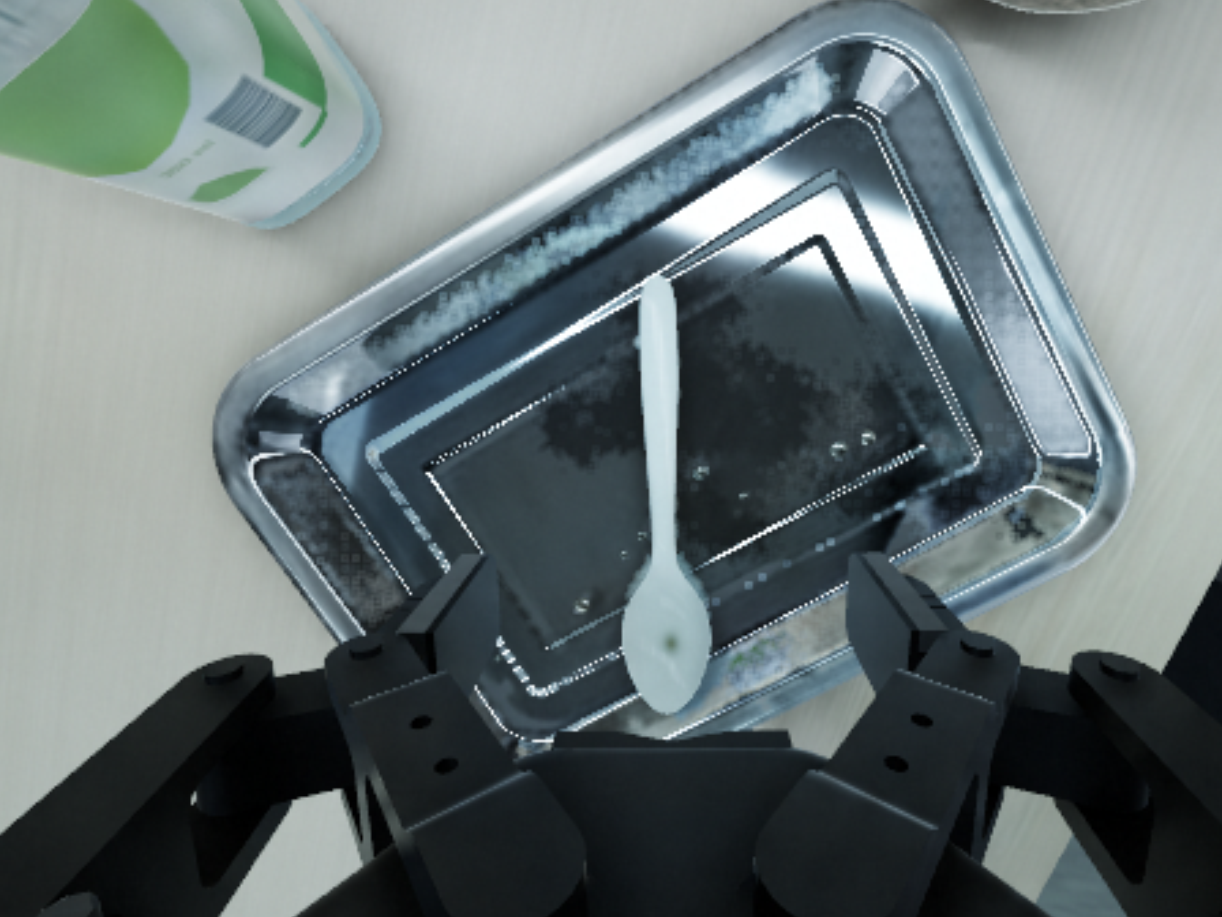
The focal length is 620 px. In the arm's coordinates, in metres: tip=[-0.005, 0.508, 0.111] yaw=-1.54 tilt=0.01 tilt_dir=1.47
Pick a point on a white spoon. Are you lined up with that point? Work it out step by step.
White spoon: pixel (683, 639)
Spot straight below the gripper: (674, 505)
Gap right in the image ~ 0.003 m
Gap up in the image ~ -0.053 m
Image right, in the arm's axes = (cos(yaw), sin(yaw)) = (cos(-1.54), sin(-1.54)) = (0.031, -1.000)
Image up, in the arm's axes = (-sin(yaw), cos(yaw)) = (1.000, 0.031)
Move = gap right * image right + gap up * image up = 0.003 * (0.031, -1.000) + (-0.053) * (1.000, 0.031) = (-0.053, -0.005) m
Goal = tip + move = (-0.005, 0.508) + (-0.053, -0.005) = (-0.058, 0.503) m
Length of the move = sqrt((-0.053)**2 + (-0.005)**2) = 0.053 m
Lined up (within 0.02 m)? 0.053 >= 0.02, so no
